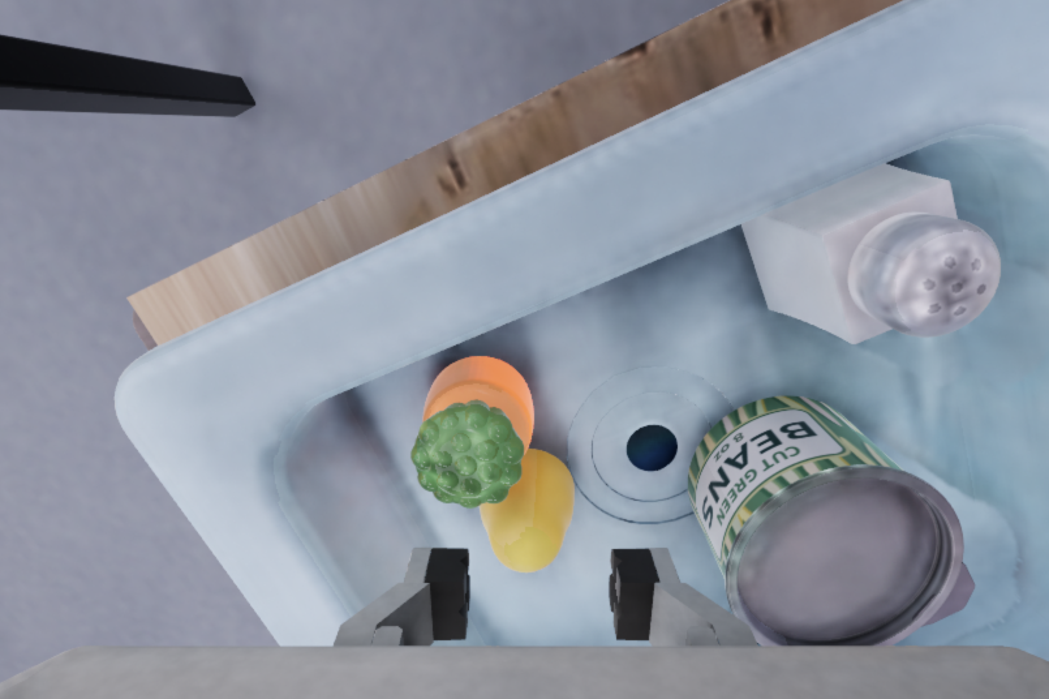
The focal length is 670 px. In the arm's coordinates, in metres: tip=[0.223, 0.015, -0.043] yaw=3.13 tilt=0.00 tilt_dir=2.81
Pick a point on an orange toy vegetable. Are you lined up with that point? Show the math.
Orange toy vegetable: pixel (477, 406)
Where the gripper would land: (537, 517)
Error right in the image ≈ -0.017 m
Error up in the image ≈ 0.038 m
Image right, in the arm's axes = (cos(yaw), sin(yaw)) = (cos(3.13), sin(3.13)) = (-1.000, 0.012)
Image up, in the arm's axes = (-sin(yaw), cos(yaw)) = (-0.012, -1.000)
Move = error right · image right + error up · image up = -0.017 · (-1.000, 0.012) + 0.038 · (-0.012, -1.000) = (0.017, -0.038) m
Goal = tip + move = (0.223, 0.015) + (0.017, -0.038) = (0.240, -0.023) m
Length of the move = √(0.017² + (-0.038)²) = 0.042 m
Lined up (within 0.02 m)? 0.042 ≥ 0.02, so no
